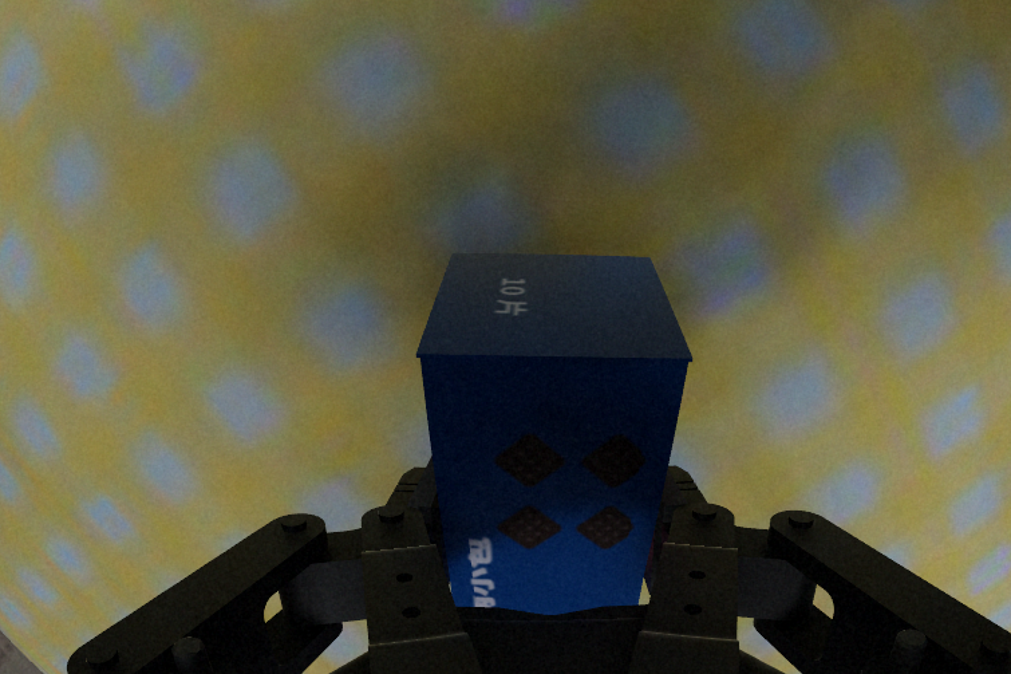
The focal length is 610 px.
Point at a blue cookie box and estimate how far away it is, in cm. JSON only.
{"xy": [514, 353], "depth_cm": 9.9}
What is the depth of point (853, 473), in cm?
21.7
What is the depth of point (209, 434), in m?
0.21
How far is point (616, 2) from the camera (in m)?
0.16
